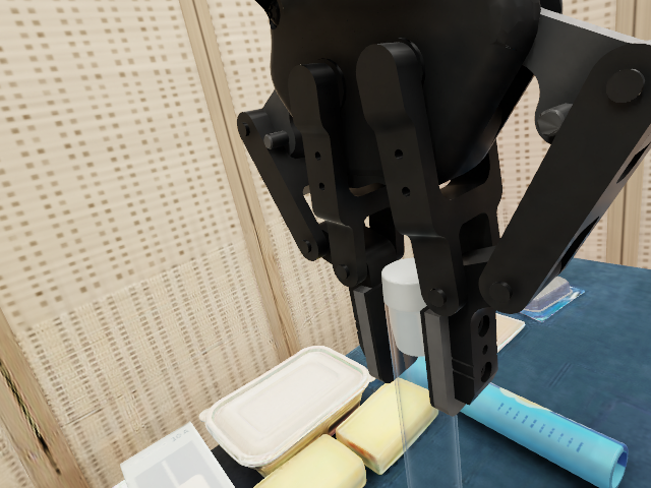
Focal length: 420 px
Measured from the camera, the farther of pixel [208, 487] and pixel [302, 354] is pixel [302, 354].
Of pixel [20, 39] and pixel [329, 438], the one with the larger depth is pixel [20, 39].
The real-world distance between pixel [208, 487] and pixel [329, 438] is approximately 13.0 cm.
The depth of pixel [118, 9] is 73.5 cm.
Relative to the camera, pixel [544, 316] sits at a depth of 63.8 cm.
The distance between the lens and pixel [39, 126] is 69.0 cm.
